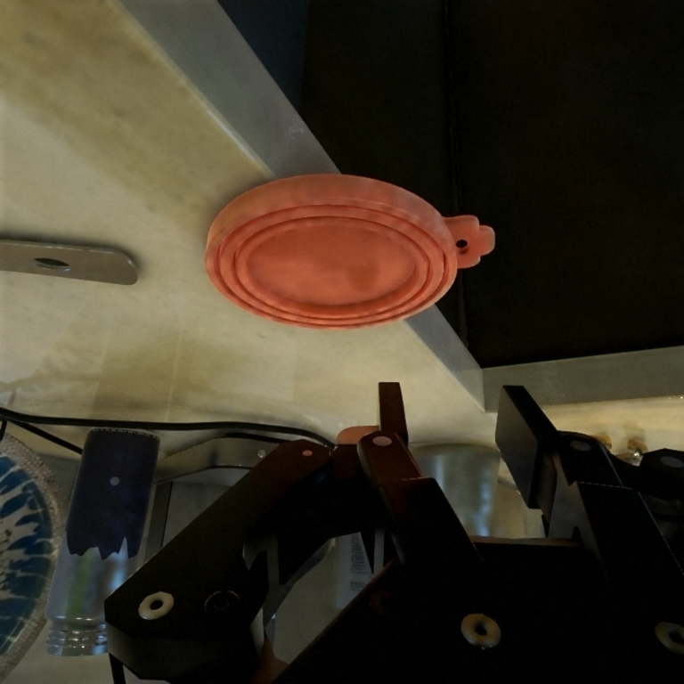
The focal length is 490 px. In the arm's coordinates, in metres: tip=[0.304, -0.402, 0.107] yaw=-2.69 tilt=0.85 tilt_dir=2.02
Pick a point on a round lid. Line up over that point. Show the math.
Round lid: pixel (271, 232)
Going straight down, the gripper lands at: (441, 277)
Offset right in the image: about -0.059 m
Offset up in the image: about 0.029 m
Image right, in the arm's axes = (cos(yaw), sin(yaw)) = (cos(-2.69), sin(-2.69)) = (-0.900, -0.436)
Image up, in the arm's axes = (-sin(yaw), cos(yaw)) = (0.436, -0.900)
Move = offset right * image right + offset up * image up = -0.059 * (-0.900, -0.436) + 0.029 * (0.436, -0.900) = (0.066, 0.000) m
New position = tip + move = (0.304, -0.402) + (0.066, 0.000) = (0.370, -0.402) m
Distance to move = sqrt(0.066^2 + 0.000^2) = 0.066 m
Already lined up (within 0.02 m)? 0.066 >= 0.02, so no
